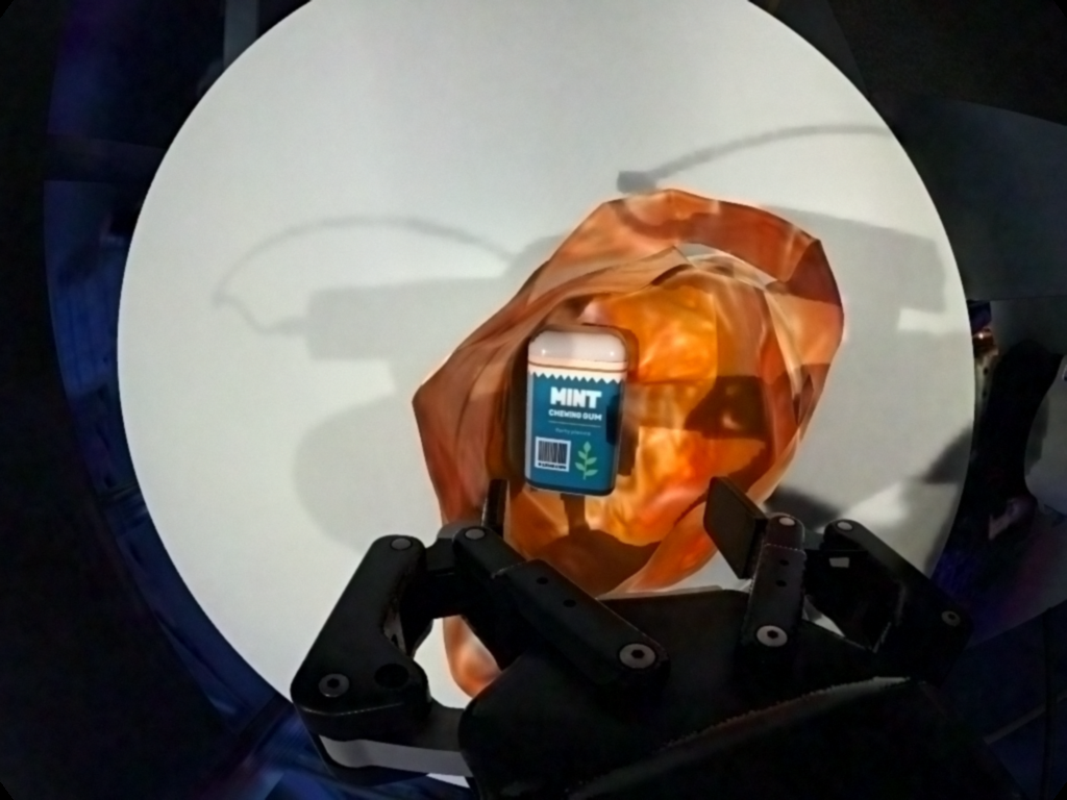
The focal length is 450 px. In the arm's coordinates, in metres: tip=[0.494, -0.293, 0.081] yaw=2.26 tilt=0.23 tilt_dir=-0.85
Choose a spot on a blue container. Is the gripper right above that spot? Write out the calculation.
Blue container: pixel (557, 365)
Where the gripper would land: (618, 427)
Offset right in the picture ≈ -0.034 m
Offset up in the picture ≈ 0.034 m
Picture right, in the arm's axes = (cos(yaw), sin(yaw)) = (cos(2.26), sin(2.26)) = (-0.636, 0.772)
Picture up, in the arm's axes = (-sin(yaw), cos(yaw)) = (-0.772, -0.636)
Move = offset right * picture right + offset up * picture up = -0.034 * (-0.636, 0.772) + 0.034 * (-0.772, -0.636) = (-0.005, -0.048) m
Target = tip + move = (0.494, -0.293) + (-0.005, -0.048) = (0.489, -0.341) m
Distance to move = sqrt((-0.005)^2 + (-0.048)^2) = 0.048 m
Lined up (within 0.02 m)? 0.048 >= 0.02, so no
